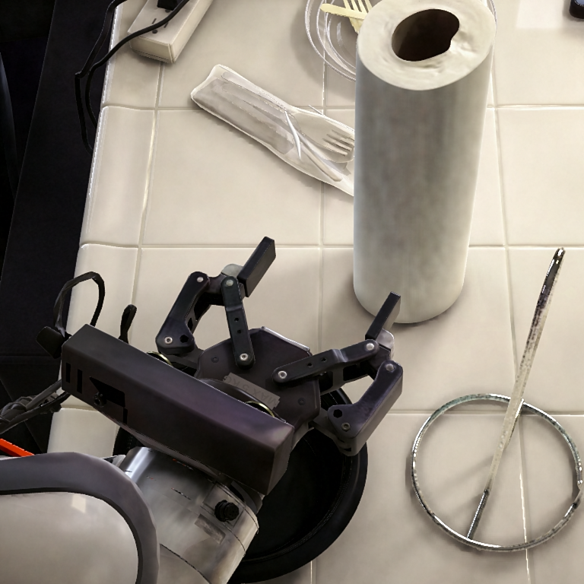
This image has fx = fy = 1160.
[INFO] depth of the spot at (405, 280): 0.875 m
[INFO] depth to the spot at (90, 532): 0.496 m
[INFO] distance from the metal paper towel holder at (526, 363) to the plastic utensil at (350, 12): 0.524 m
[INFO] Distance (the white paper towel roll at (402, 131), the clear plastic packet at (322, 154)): 0.286 m
